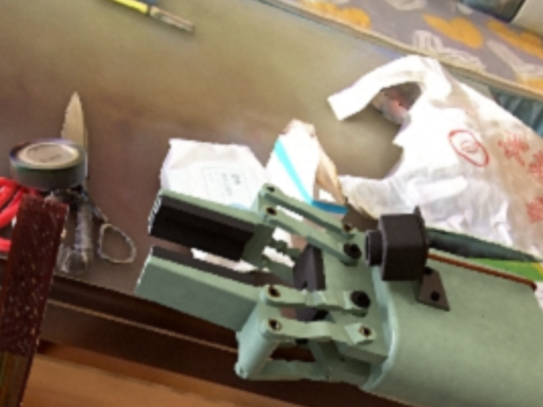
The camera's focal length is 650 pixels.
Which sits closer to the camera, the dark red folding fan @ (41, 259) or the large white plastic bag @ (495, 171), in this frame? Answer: The dark red folding fan.
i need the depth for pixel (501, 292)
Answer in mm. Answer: Around 354 mm.
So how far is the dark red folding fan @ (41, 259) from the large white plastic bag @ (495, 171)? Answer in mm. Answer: Around 592 mm.
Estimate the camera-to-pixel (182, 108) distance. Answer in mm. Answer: Around 767 mm.
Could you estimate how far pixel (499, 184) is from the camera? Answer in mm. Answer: Around 767 mm.
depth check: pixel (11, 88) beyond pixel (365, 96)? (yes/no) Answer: No.
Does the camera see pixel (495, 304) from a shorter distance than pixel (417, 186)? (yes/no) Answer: Yes.
